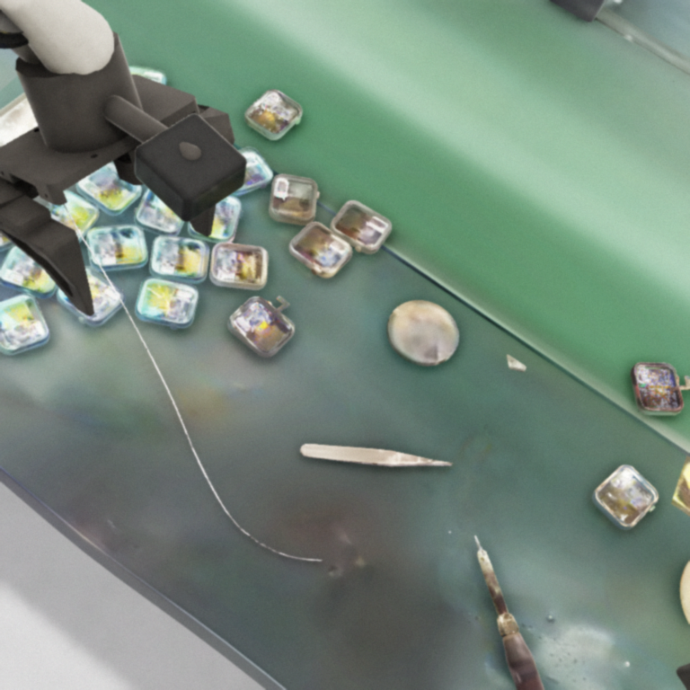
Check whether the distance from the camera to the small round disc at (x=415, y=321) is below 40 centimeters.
no
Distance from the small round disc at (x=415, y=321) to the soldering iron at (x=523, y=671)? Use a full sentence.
As the crow flies, the soldering iron at (x=523, y=671) to the small round disc at (x=415, y=321) is 27.6 centimeters.
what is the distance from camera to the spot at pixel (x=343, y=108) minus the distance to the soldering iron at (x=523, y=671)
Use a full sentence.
The depth of the spot at pixel (x=343, y=108) exceeds that of the soldering iron at (x=523, y=671) by 23.6 centimeters.
